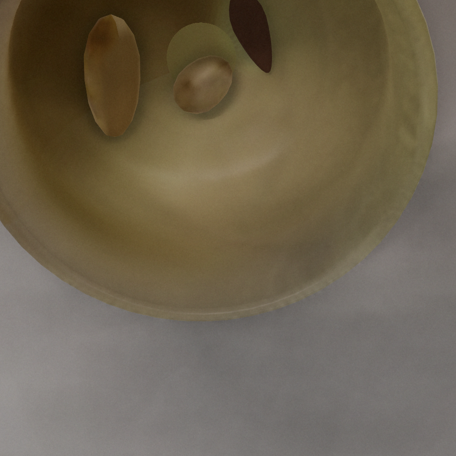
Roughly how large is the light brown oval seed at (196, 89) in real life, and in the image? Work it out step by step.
Real span ≈ 1.4 cm
Opposite edges: (179, 106), (227, 61)
Span in the image = √((227 − 179)² + (106 − 61)²) = 66 px
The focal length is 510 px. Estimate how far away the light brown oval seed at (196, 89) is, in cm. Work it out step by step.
Distance from the camera = focal length × real span ÷ span in the image = 510 × 1.4 ÷ 66 = 10.8 cm
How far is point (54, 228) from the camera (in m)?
0.089
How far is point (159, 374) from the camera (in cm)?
18.0
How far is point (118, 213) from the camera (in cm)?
11.8
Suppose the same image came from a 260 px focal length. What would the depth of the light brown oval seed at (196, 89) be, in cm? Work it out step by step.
Distance from the camera = focal length × real span ÷ span in the image = 260 × 1.4 ÷ 66 = 5.5 cm
